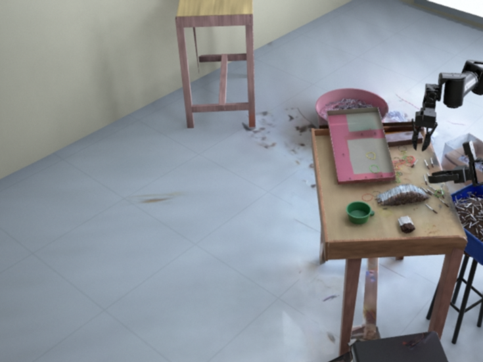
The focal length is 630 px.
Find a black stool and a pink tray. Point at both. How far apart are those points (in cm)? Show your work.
Black stool: pixel (453, 299), depth ≈ 317.9 cm
Pink tray: pixel (355, 129), depth ≈ 285.9 cm
Gap across the image ≈ 97.5 cm
Depth gap = 317.9 − 285.9 = 32.0 cm
Distance = √(gap across the image² + depth gap²) = √(97.5² + 32.0²) = 102.6 cm
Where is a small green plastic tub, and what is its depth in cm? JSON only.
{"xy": [361, 214], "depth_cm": 248.8}
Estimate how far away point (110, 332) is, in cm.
297.0
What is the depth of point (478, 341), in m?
3.029
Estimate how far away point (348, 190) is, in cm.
260.2
